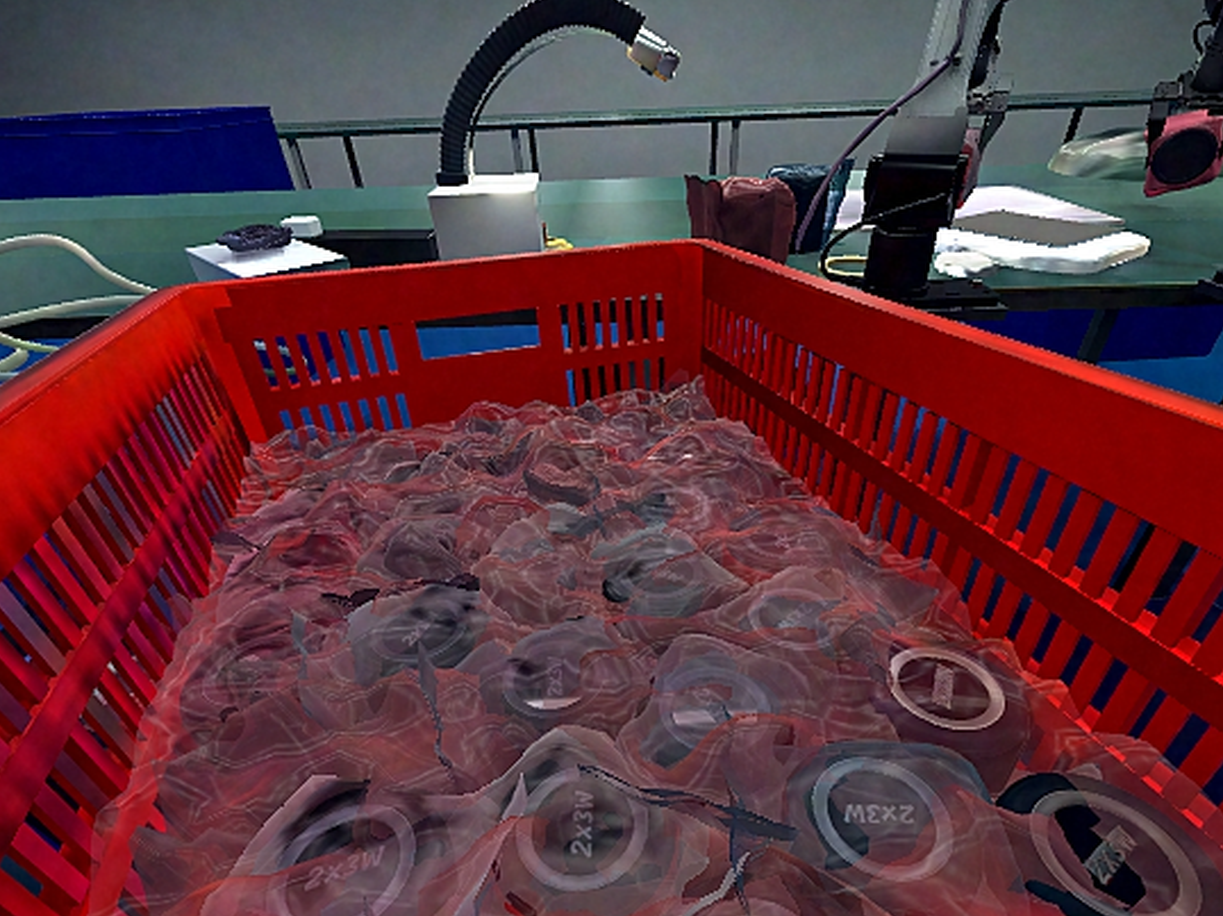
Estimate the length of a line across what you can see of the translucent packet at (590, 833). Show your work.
Real span: about 5.4 cm
Edges: (531, 890), (636, 791)
Apparent span = sqrt((636 - 531)^2 + (890 - 791)^2) = 144 px
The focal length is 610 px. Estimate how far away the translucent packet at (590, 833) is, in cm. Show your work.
Depth = focal length * real span / apparent span = 610 * 5.4 / 144 = 22.9 cm
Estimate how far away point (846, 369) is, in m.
0.414
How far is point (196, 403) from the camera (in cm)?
45.2
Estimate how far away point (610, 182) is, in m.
1.524
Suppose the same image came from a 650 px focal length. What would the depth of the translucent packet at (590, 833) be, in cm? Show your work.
Depth = focal length * real span / apparent span = 650 * 5.4 / 144 = 24.4 cm
